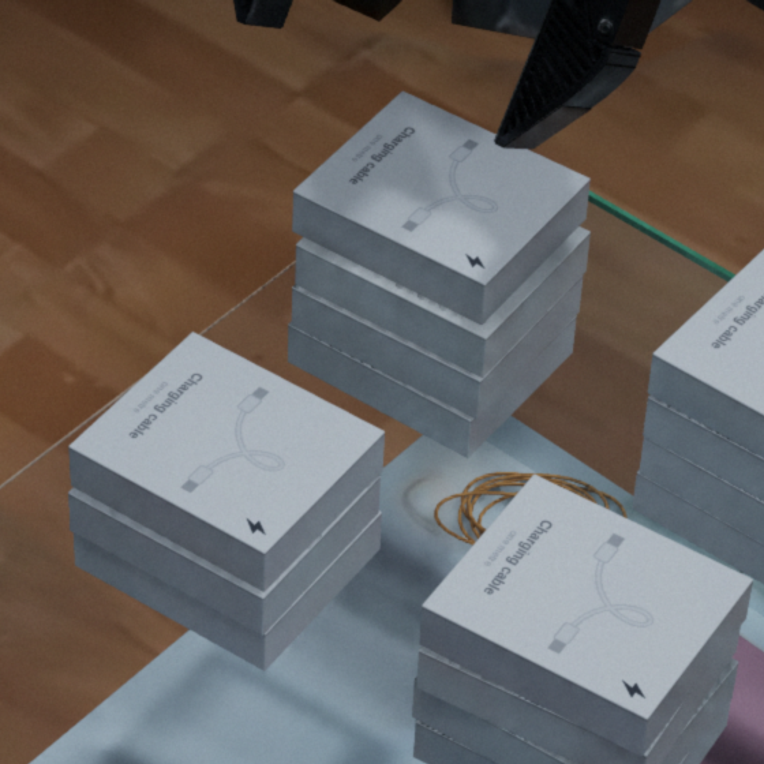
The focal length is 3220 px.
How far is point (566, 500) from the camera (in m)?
1.023
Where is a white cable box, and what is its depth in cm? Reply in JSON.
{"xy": [253, 480], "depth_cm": 104.9}
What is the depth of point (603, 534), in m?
1.013
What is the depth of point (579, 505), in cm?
102.1
